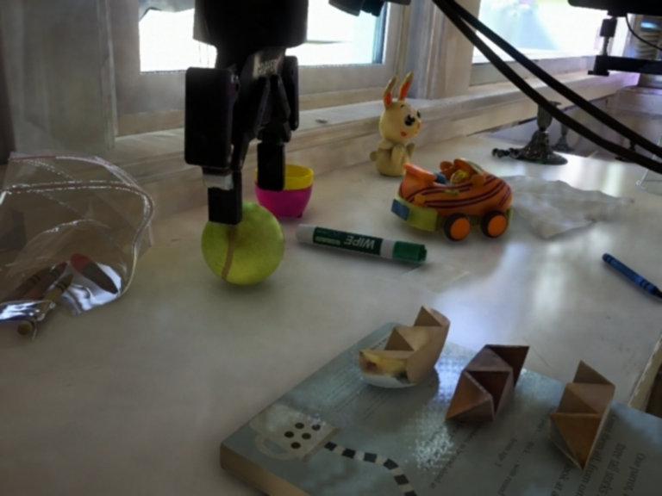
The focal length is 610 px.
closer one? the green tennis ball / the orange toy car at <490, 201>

the green tennis ball

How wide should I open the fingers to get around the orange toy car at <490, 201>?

117 mm

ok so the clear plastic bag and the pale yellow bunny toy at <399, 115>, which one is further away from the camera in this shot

the pale yellow bunny toy

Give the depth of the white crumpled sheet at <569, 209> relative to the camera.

693 mm

